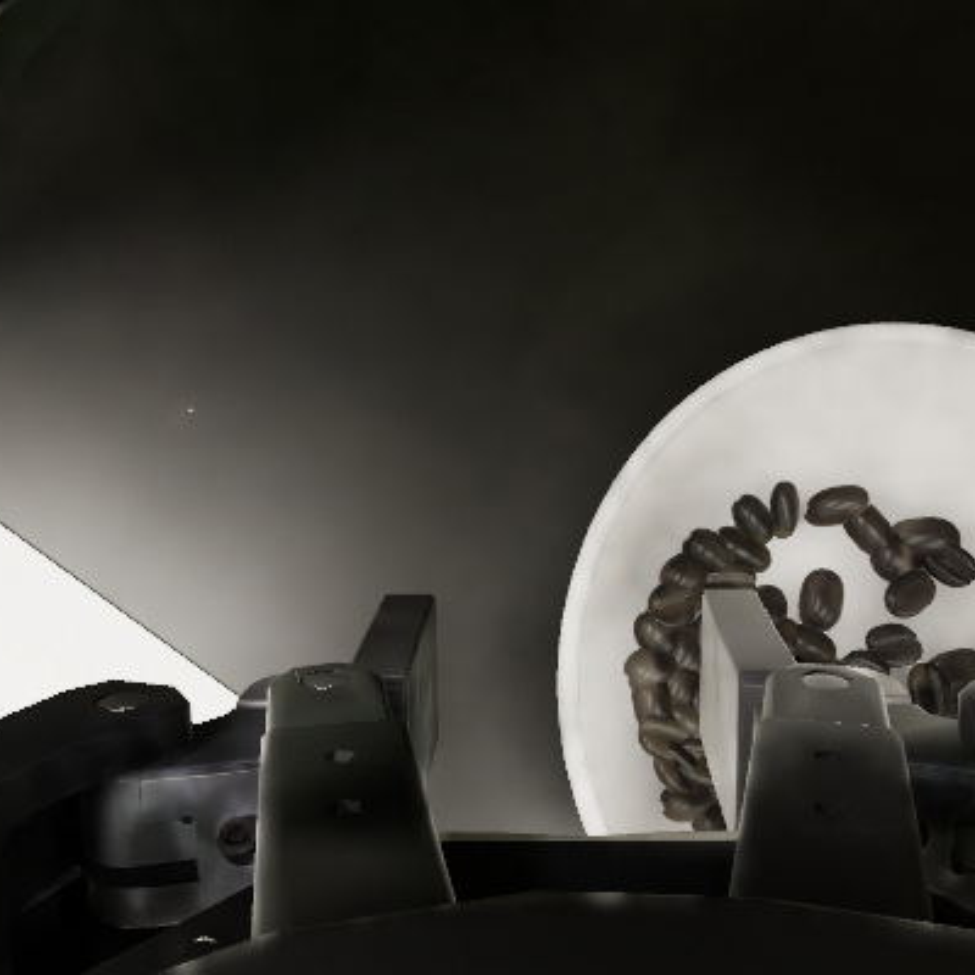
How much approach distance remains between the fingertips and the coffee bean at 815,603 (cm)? Roughly 5.6 centimetres.
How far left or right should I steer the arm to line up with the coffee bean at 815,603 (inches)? Just about 1.9 inches right.
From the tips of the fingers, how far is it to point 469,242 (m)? 0.105 metres.
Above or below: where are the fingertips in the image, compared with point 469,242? The fingertips appear below point 469,242 in the image.
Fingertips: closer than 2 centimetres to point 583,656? no
